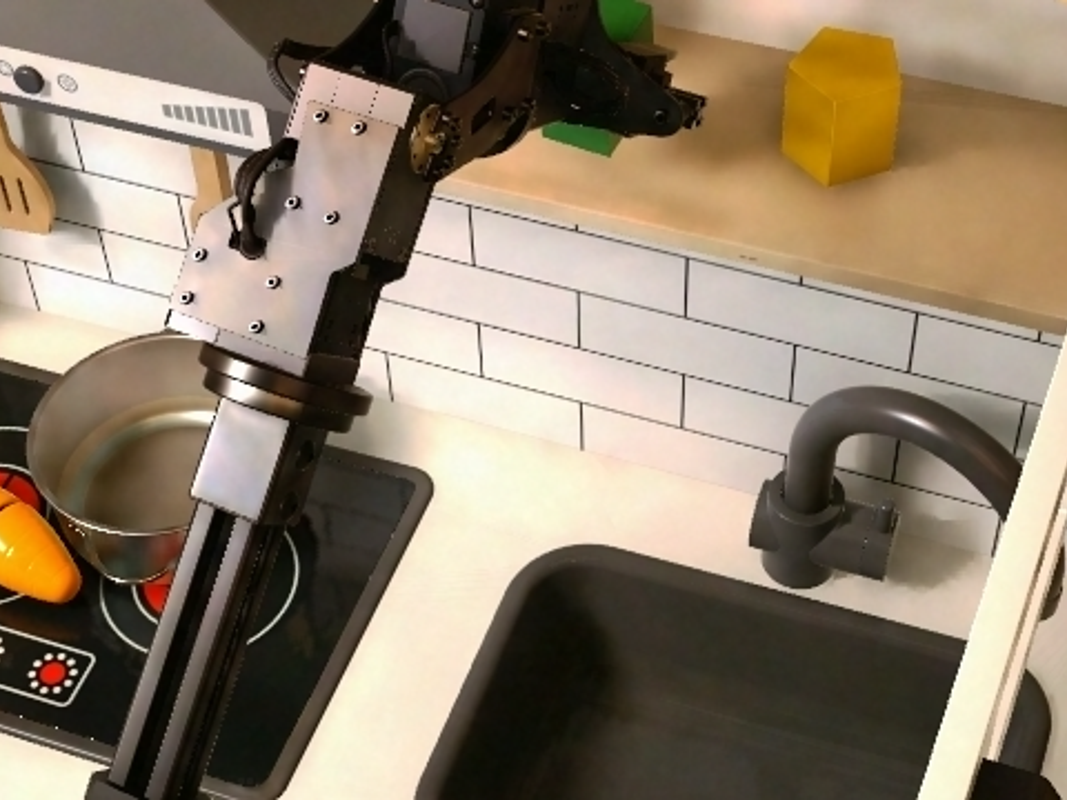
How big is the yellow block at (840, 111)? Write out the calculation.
Actual size ≈ 5.4 cm
Endpoints: (831, 186), (850, 31)
Size in the image = √((850 - 831)² + (186 - 31)²) = 156 px
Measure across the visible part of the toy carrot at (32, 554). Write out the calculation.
Actual size ≈ 3.3 cm
Endpoints: (2, 585), (55, 532)
Size in the image = √((55 - 2)² + (585 - 532)²) = 75 px
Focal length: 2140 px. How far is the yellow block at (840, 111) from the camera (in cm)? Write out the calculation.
Depth = focal length × actual size / size in the image = 2140 × 5.4 / 156 = 74.1 cm
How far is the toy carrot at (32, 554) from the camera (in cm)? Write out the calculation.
Depth = focal length × actual size / size in the image = 2140 × 3.3 / 75 = 94.2 cm
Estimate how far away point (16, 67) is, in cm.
79.8
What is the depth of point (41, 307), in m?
1.095
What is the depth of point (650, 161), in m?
0.765
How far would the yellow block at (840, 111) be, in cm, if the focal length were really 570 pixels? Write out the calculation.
Depth = focal length × actual size / size in the image = 570 × 5.4 / 156 = 19.7 cm
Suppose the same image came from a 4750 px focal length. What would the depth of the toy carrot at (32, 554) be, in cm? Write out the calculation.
Depth = focal length × actual size / size in the image = 4750 × 3.3 / 75 = 209.0 cm
